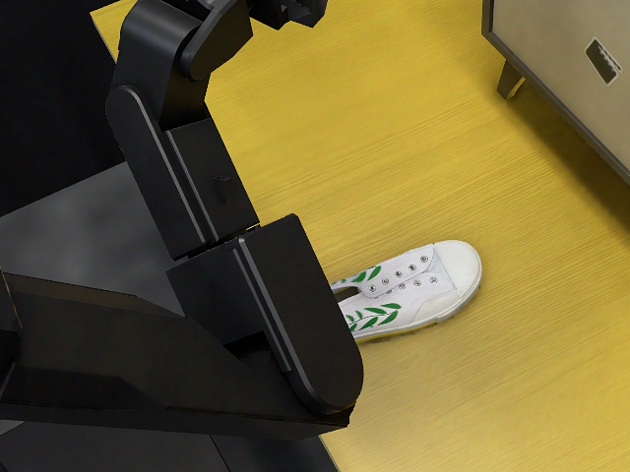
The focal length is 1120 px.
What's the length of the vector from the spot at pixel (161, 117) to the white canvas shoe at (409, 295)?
483 millimetres.
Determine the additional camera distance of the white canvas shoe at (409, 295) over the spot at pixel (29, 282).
536 millimetres.
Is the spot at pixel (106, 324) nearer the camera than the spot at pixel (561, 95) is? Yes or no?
Yes.
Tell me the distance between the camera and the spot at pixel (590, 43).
1187 millimetres.
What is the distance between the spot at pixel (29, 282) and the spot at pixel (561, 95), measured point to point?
746 millimetres.
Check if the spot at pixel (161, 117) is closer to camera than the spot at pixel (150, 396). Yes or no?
No.
